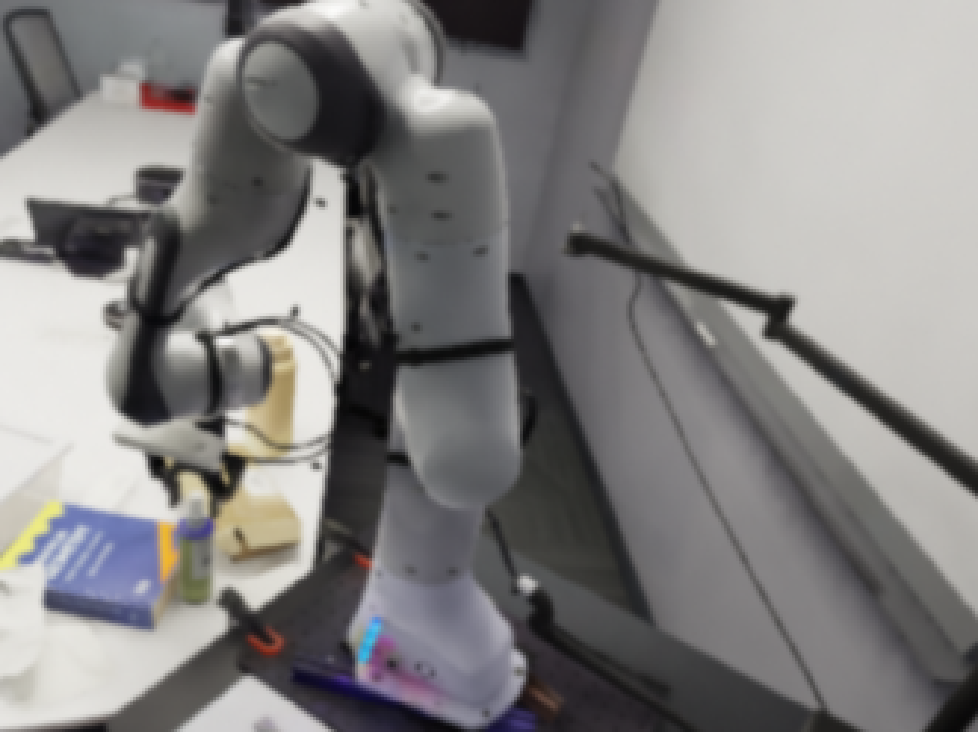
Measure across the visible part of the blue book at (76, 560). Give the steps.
Actual size ≈ 25.1 cm
Edge pixels: (9, 547), (176, 580)
Size in the image = sqrt((176 - 9)^2 + (580 - 547)^2) = 170 px
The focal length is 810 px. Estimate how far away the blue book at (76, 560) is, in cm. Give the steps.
Depth = focal length * actual size / size in the image = 810 * 25.1 / 170 = 119.6 cm
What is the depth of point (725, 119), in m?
2.17
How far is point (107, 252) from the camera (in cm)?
207.6
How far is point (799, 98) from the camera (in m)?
1.81
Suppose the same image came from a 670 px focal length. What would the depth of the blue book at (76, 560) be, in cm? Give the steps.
Depth = focal length * actual size / size in the image = 670 * 25.1 / 170 = 98.9 cm
